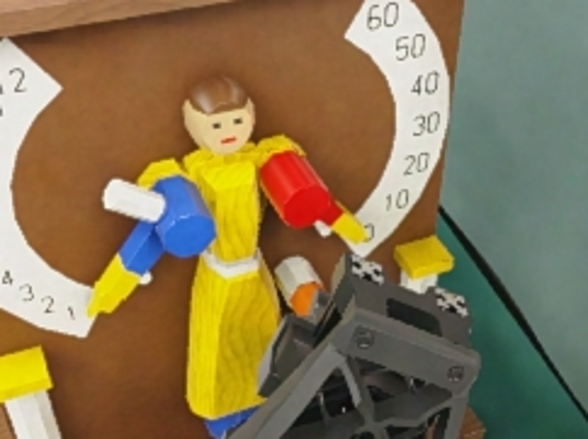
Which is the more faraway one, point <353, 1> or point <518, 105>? Point <518, 105>
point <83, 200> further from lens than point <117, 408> No
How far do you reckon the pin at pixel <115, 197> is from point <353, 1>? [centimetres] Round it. 11 cm
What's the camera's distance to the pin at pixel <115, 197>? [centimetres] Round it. 31 cm
